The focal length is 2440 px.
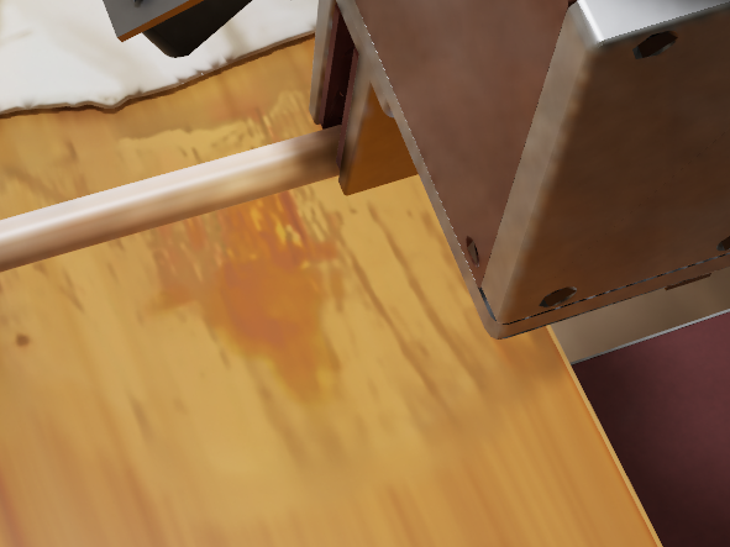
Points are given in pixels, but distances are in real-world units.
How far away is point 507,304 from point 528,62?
0.050 meters

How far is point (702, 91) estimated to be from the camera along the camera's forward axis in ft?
0.936

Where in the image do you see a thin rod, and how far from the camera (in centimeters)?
[143, 212], 43.7 centimeters

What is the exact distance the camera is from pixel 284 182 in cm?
44.3

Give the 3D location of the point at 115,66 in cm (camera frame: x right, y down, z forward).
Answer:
(-7.5, -6.3, 73.6)

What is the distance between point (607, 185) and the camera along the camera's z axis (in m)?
0.301

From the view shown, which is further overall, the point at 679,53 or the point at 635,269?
the point at 635,269

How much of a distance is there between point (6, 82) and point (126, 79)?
36 mm

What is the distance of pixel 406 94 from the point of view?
13.40 inches

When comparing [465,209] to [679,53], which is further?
[465,209]

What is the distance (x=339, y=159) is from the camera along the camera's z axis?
44.1cm

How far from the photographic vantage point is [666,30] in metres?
0.266

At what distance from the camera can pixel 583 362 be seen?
1238mm

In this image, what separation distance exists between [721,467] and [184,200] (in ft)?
2.637

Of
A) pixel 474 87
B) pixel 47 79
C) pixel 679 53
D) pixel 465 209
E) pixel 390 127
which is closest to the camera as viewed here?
pixel 679 53

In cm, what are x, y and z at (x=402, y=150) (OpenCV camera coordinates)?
(0.7, -2.2, 43.3)

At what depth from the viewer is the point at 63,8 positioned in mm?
747
